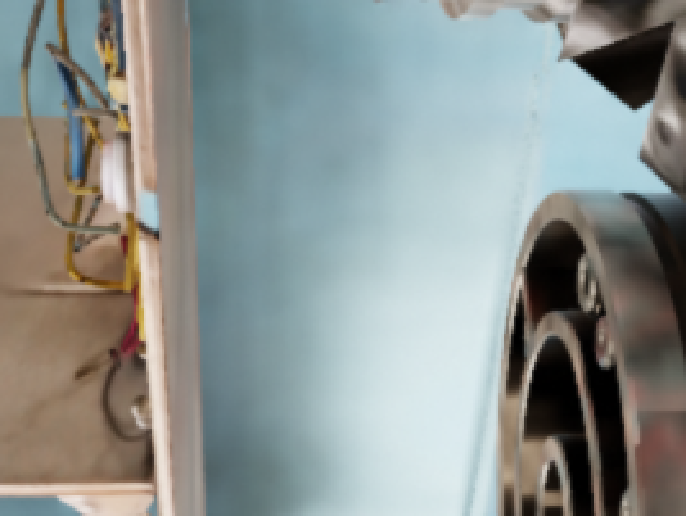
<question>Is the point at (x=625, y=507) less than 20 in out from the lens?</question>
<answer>yep</answer>
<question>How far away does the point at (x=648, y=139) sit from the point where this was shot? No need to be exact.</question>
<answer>22 cm</answer>
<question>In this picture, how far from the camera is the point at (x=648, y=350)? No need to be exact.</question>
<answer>21 cm</answer>
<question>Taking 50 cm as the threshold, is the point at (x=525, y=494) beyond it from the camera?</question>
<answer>nope</answer>
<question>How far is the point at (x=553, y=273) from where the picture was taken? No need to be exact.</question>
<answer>29 cm</answer>
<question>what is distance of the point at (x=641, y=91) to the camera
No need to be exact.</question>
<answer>22 cm</answer>
